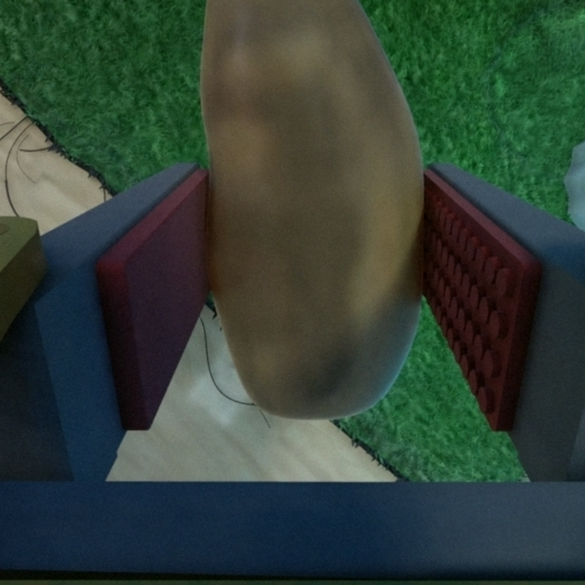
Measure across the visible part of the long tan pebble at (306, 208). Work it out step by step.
Physical size ≈ 3.7 cm
Edge pixels: (207, 212), (423, 204)
Size in the image = √((423 - 207)² + (212 - 204)²) = 216 px
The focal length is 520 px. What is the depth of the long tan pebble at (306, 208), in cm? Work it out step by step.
Distance from the camera = focal length × physical size / size in the image = 520 × 3.7 / 216 = 8.9 cm
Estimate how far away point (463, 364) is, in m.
0.070
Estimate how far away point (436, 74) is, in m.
0.293
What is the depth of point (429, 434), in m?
0.270
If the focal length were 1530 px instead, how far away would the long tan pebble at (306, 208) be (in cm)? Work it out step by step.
Distance from the camera = focal length × physical size / size in the image = 1530 × 3.7 / 216 = 26.2 cm
